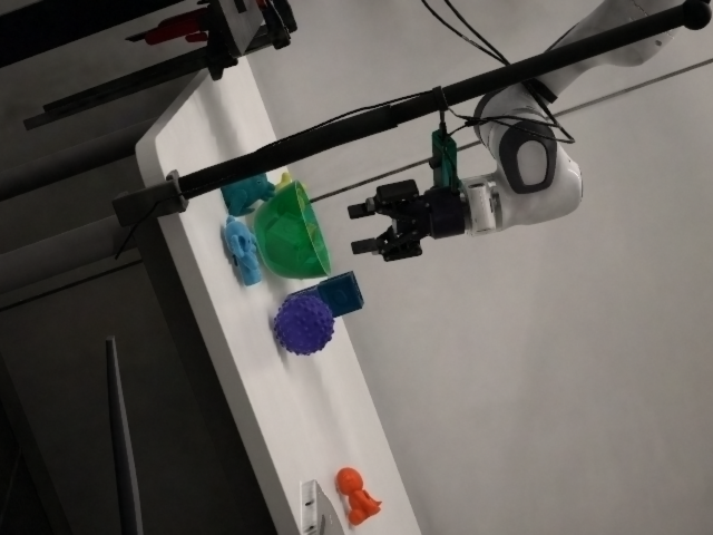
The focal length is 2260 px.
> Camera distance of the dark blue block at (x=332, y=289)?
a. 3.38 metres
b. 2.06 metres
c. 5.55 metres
a
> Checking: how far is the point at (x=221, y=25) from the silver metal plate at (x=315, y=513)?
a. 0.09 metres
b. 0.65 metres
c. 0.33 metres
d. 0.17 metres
b
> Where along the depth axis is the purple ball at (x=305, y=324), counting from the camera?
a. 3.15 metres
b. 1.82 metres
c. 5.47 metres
a
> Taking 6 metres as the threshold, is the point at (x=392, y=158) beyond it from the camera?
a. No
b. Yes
a
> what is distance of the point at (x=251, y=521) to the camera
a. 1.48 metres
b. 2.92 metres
b
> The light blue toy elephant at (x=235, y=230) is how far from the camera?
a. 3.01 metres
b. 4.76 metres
a
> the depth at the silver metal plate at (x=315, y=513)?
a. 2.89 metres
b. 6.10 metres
a
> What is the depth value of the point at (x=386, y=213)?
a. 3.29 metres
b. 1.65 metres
a
